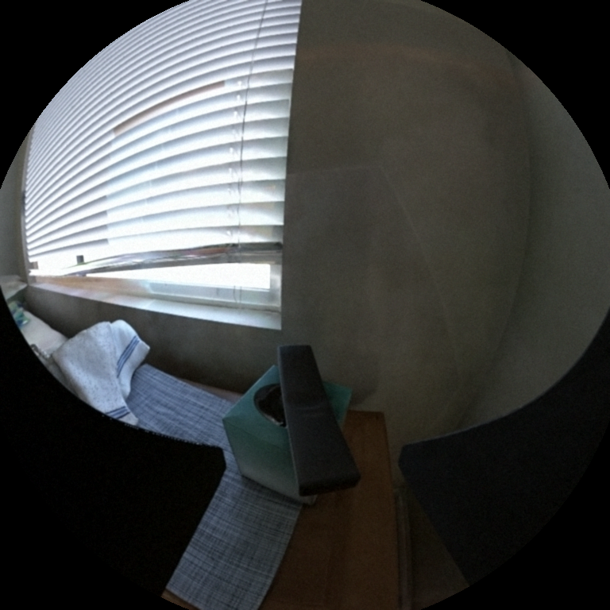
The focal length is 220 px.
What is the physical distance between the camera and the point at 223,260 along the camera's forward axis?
0.418m

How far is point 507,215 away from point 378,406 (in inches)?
19.38

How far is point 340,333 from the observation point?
414mm

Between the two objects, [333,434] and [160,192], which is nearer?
[333,434]

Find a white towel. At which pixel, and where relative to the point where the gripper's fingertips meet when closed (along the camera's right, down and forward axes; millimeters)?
(111, 362), offset (-381, 50, 240)

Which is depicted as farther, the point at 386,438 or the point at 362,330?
the point at 362,330

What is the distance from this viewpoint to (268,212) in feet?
1.274

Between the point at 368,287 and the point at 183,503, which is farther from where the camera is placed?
the point at 368,287

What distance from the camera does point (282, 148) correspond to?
0.342 m

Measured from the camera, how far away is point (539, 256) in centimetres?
24.7

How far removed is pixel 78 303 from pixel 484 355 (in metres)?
1.277

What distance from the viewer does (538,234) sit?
242mm

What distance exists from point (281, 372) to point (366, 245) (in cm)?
24.0

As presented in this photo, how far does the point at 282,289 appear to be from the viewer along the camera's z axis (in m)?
0.400

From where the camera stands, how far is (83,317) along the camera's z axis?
0.558 metres

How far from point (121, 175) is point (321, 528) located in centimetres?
82.5

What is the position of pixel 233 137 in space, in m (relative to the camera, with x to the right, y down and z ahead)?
(-0.142, -0.333, 0.342)

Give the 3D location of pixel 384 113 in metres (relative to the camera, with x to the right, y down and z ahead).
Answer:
(0.133, -0.319, 0.261)

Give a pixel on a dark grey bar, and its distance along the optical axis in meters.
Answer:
(314, 466), 0.134 meters
